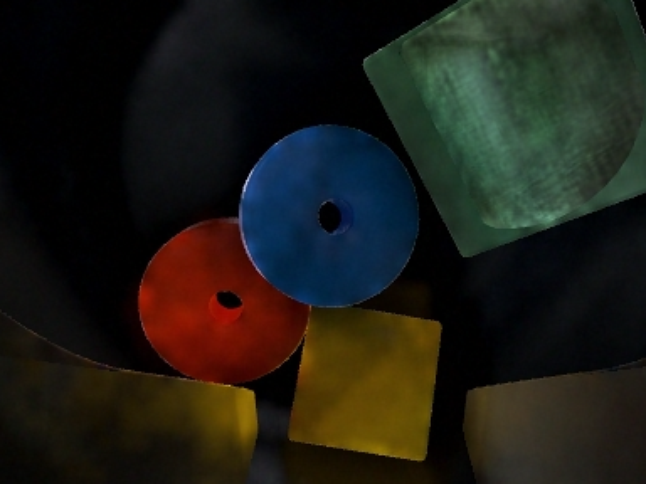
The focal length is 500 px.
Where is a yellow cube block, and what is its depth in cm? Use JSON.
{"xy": [347, 375], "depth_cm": 10.5}
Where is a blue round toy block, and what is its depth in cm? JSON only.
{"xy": [374, 190], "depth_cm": 10.1}
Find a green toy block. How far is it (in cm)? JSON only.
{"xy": [500, 133], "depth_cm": 7.8}
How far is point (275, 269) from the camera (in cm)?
9.6
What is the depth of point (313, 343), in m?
0.106
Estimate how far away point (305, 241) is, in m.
0.098
